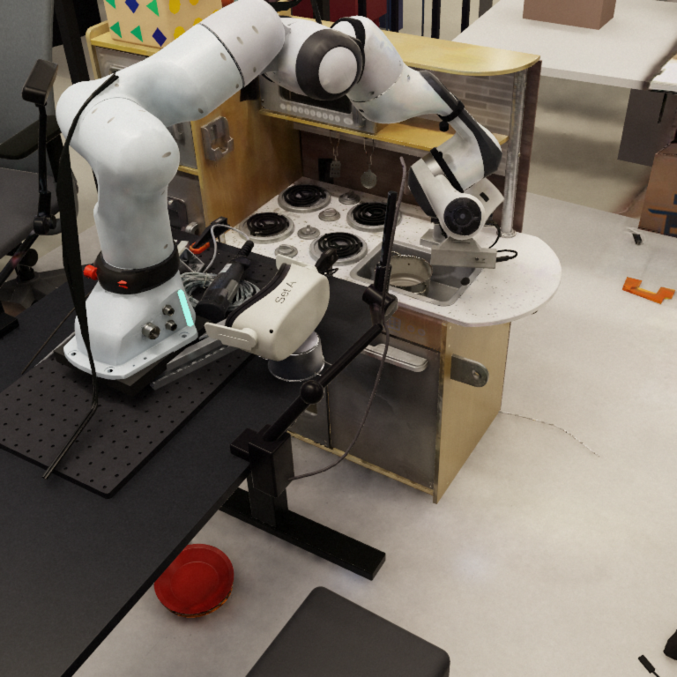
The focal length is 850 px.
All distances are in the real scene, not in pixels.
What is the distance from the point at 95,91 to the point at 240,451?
551 millimetres

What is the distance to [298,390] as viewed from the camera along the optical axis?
1369 mm

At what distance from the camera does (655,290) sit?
277.2cm

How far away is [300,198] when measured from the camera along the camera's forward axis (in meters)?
2.129

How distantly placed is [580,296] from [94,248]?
1.723 meters

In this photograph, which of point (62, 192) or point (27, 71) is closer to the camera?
point (62, 192)

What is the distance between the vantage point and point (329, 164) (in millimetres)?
2192

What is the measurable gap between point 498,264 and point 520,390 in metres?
0.622

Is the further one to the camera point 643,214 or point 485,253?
point 643,214

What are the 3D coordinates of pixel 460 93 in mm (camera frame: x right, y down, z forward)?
(267, -535, 1857)

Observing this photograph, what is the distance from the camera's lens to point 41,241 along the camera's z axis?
314.9 centimetres

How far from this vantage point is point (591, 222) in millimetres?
3126

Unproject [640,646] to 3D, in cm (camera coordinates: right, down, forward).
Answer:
(62.8, 64.1, 176.6)

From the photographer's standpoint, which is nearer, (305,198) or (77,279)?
(77,279)

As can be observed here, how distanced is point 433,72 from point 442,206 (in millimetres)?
469

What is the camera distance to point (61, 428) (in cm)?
129.8

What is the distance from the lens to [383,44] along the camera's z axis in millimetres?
1361

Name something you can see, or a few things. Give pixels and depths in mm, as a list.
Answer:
- white vr headset (298, 298): 1304 mm
- grey cable (197, 278): 1593 mm
- black cylinder (226, 281): 1515 mm
